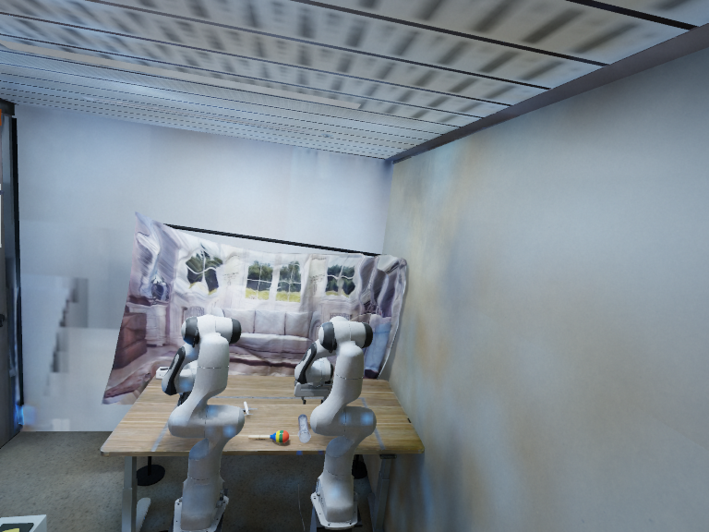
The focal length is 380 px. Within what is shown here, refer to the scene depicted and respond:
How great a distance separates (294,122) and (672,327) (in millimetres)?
1803

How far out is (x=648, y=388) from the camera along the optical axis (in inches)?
31.46

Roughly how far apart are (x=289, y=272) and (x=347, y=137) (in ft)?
2.974

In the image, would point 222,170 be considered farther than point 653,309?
Yes

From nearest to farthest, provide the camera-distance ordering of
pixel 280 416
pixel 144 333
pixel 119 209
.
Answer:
pixel 280 416 < pixel 144 333 < pixel 119 209

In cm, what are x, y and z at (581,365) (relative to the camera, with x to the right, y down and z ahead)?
(59.2, 25.9, 98.3)

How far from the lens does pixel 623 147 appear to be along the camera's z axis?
917 mm

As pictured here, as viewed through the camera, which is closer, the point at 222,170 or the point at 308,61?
the point at 308,61

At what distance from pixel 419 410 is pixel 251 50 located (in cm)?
180.3

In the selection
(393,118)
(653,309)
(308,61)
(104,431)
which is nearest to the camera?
(653,309)

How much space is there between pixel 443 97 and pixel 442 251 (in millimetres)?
846

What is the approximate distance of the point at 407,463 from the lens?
2.112 m

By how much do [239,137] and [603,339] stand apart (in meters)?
2.639

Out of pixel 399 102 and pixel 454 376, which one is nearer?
pixel 399 102

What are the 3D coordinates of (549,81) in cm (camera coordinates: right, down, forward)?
(53.0, -50.0, 102.2)

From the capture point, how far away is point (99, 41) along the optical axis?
1.132 meters

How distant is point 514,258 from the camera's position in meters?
1.316

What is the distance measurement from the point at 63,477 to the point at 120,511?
0.553m

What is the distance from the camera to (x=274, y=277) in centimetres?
238.6

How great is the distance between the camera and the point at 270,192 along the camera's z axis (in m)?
2.947

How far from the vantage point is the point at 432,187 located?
7.110ft

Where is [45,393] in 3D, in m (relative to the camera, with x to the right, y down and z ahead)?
(-2.380, 0.985, 2.900)

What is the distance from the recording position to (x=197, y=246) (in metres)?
2.233
